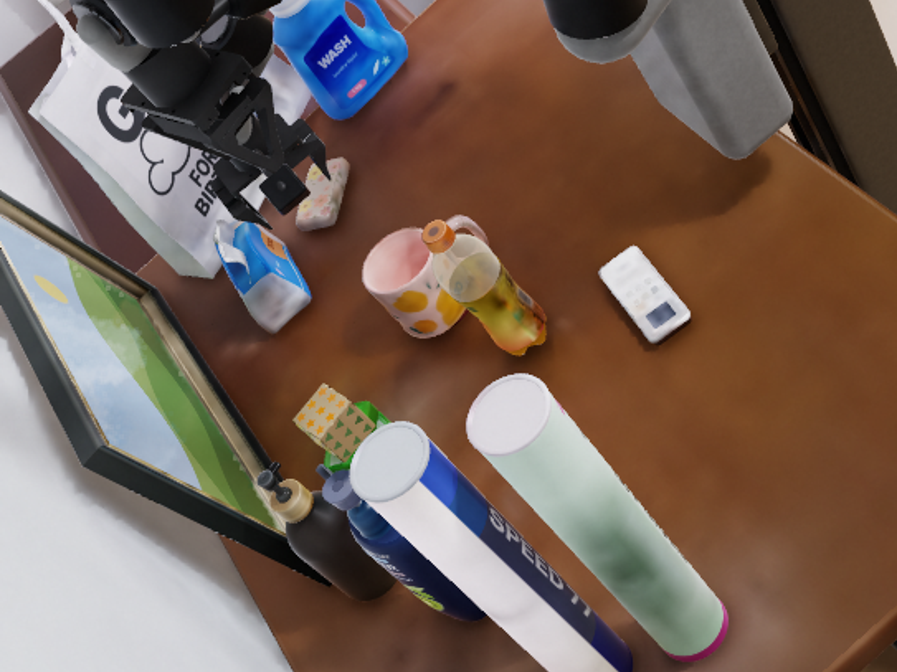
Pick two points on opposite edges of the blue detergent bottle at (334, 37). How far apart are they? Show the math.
Actual size ≈ 14.7 cm
Endpoints: (294, 69), (378, 3)
Size in pixels = √((378 − 294)² + (69 − 3)²) = 107 px
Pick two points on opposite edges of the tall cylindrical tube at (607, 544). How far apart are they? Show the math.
Actual size ≈ 6.7 cm
Endpoints: (585, 565), (645, 511)
Size in pixels = √((645 − 585)² + (565 − 511)²) = 81 px
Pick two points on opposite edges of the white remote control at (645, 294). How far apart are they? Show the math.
Actual size ≈ 5.3 cm
Endpoints: (626, 310), (665, 280)
Size in pixels = √((665 − 626)² + (310 − 280)²) = 49 px
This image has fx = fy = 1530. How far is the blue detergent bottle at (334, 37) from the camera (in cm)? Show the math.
Distance from the camera = focal length × actual size ÷ size in pixels = 1530 × 14.7 ÷ 107 = 210.2 cm
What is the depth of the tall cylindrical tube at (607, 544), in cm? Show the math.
Distance from the camera = focal length × actual size ÷ size in pixels = 1530 × 6.7 ÷ 81 = 126.6 cm
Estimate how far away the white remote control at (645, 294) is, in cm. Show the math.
Distance from the camera = focal length × actual size ÷ size in pixels = 1530 × 5.3 ÷ 49 = 165.5 cm
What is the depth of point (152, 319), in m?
2.008
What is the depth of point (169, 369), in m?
1.869
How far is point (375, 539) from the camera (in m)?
1.430
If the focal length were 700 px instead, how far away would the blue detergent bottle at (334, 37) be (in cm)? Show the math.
Distance from the camera = focal length × actual size ÷ size in pixels = 700 × 14.7 ÷ 107 = 96.2 cm
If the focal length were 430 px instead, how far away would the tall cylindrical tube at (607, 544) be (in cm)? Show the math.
Distance from the camera = focal length × actual size ÷ size in pixels = 430 × 6.7 ÷ 81 = 35.6 cm
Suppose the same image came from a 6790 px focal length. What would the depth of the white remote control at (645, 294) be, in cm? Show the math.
Distance from the camera = focal length × actual size ÷ size in pixels = 6790 × 5.3 ÷ 49 = 734.4 cm
